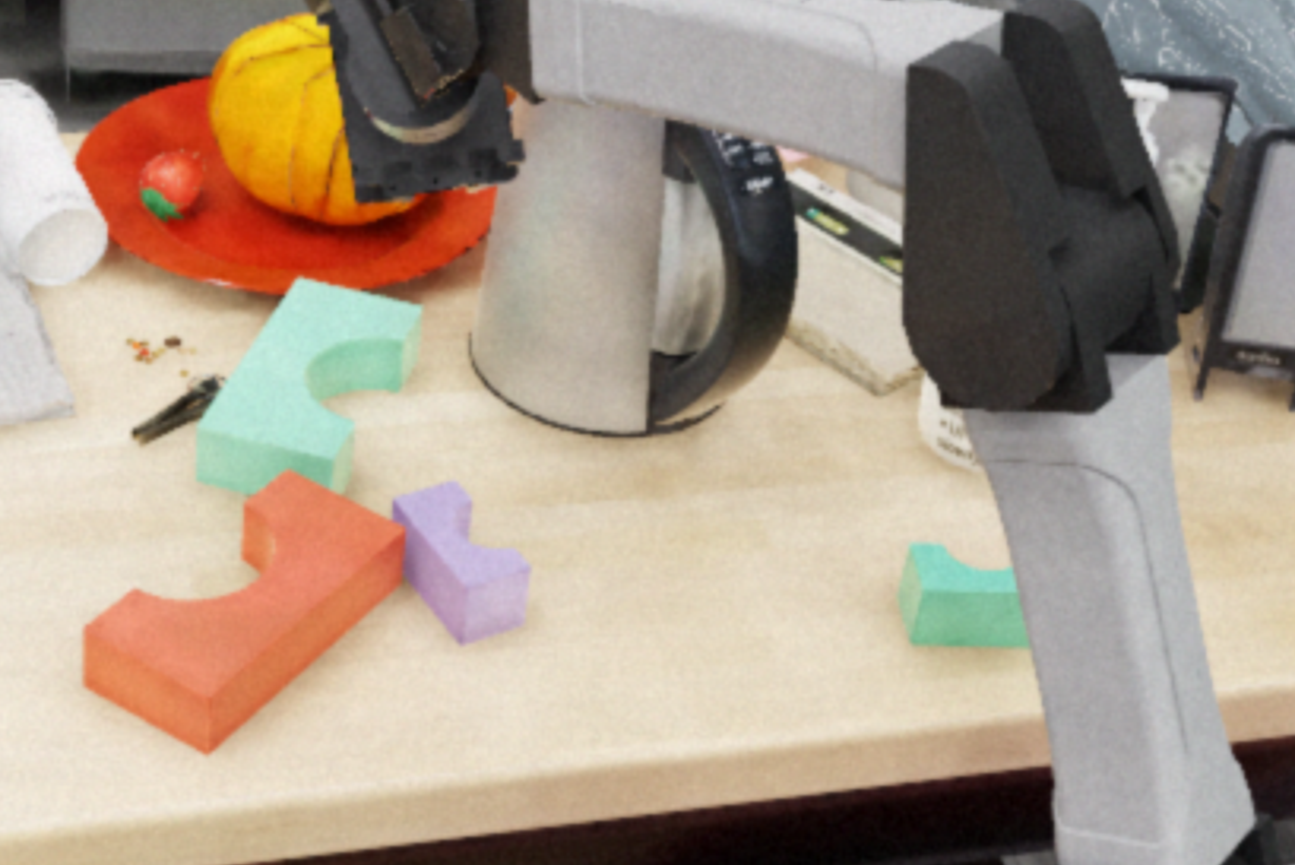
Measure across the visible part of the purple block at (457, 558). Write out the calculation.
Physical size ≈ 8.5 cm
Edges: (406, 494), (512, 627)
Size in pixels = √((512 - 406)² + (627 - 494)²) = 170 px
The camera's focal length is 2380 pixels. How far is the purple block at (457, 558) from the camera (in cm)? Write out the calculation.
Distance from the camera = focal length · physical size / size in pixels = 2380 · 8.5 / 170 = 119.0 cm
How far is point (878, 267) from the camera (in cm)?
145.4
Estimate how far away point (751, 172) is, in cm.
118.5
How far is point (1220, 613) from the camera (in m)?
1.23
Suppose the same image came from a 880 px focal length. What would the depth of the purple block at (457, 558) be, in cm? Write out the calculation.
Distance from the camera = focal length · physical size / size in pixels = 880 · 8.5 / 170 = 44.0 cm
